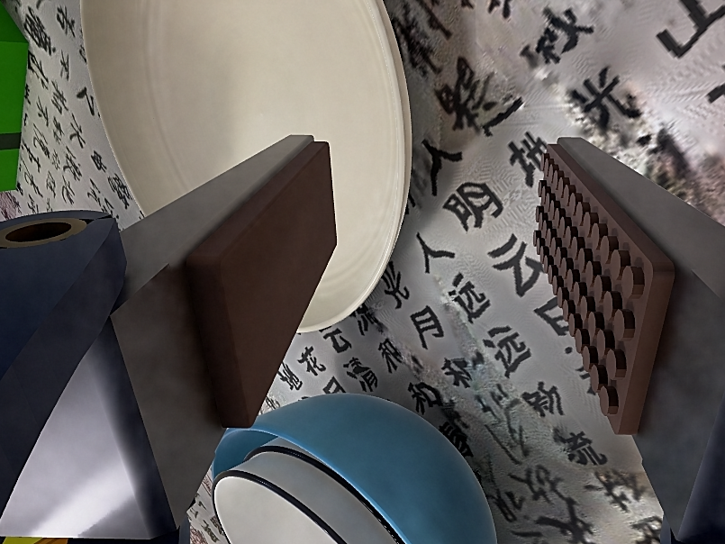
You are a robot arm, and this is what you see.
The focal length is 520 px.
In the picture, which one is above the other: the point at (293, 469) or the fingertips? The fingertips
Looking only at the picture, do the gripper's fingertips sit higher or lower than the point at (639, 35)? Lower
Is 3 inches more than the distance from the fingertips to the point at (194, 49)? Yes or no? No
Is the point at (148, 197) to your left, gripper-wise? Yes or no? Yes
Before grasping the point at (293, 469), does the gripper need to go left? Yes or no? Yes
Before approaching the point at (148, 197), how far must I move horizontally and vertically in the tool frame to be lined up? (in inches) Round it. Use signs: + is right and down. -6, 2
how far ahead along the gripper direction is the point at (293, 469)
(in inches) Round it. 2
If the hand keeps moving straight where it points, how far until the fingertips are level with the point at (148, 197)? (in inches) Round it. 7
